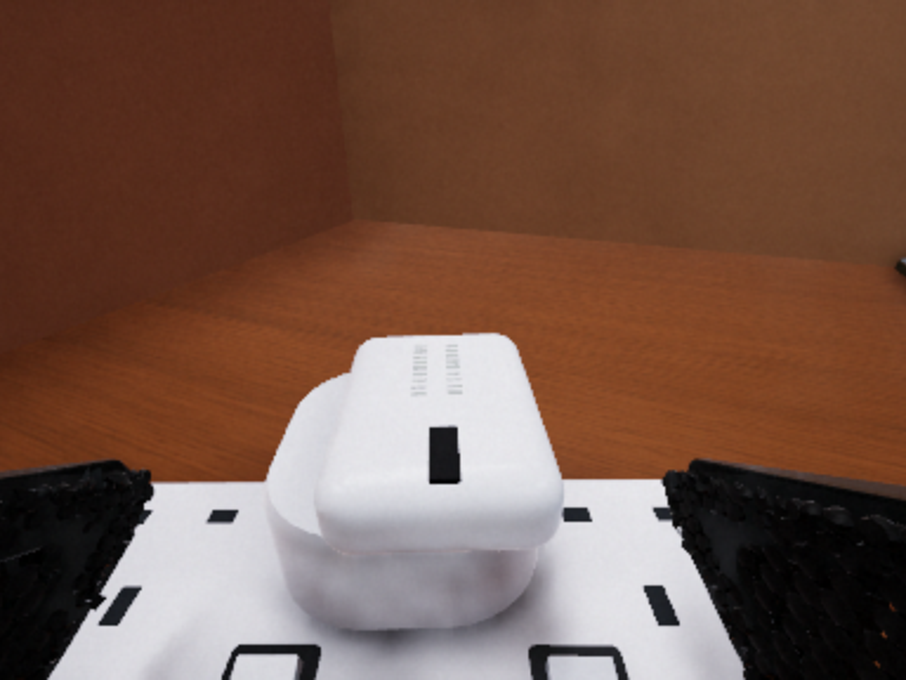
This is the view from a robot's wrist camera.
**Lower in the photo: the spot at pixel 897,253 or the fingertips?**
The fingertips

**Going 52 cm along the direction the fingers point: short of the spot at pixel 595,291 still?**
No

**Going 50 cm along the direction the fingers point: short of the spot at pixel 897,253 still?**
No

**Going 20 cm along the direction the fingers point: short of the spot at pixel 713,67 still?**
Yes

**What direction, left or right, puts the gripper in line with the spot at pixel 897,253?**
Right

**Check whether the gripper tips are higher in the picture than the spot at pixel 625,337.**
No

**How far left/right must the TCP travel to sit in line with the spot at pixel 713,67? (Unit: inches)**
8.1 in to the right

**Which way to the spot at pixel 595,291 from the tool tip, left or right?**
Right

